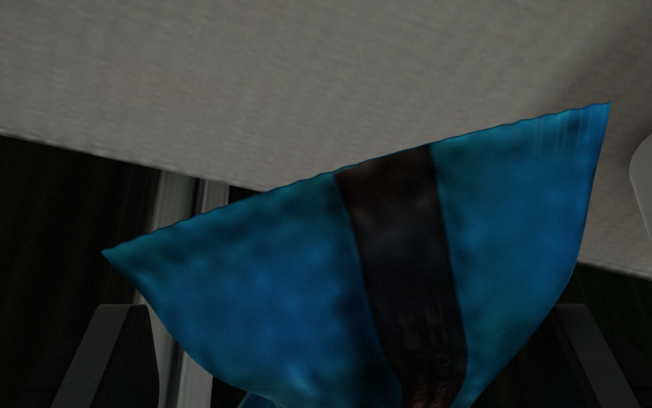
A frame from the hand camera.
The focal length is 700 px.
What's the distance to point x=317, y=337 from the camera position, in cm? No need to be exact. Tell me briefly.

It's roughly 9 centimeters from the lens.

How far away from the viewer does the small blue snack wrapper near x=250, y=279 sit, in cm? No need to be exact. Tell me briefly.

It's 10 centimeters away.

Say the depth of point x=415, y=171. I need it in cm. No need to be exact. Tell me briefly.

Depth: 9 centimeters.

distance point x=577, y=337 and the small blue snack wrapper near x=250, y=279
I need it in cm. No need to be exact. Tell me briefly.

Roughly 5 centimeters in a straight line.

Checking: how far is point x=530, y=230 from my camera right now, in cm? No need to be exact. Tell me briefly.

Around 9 centimeters.

Now find how far point x=345, y=180 is from point x=415, y=171. I need it in cm. No need to be exact. Tell me briefly.

Approximately 1 centimeter.

Is point x=345, y=180 more distant from the camera than 18 centimeters?

No

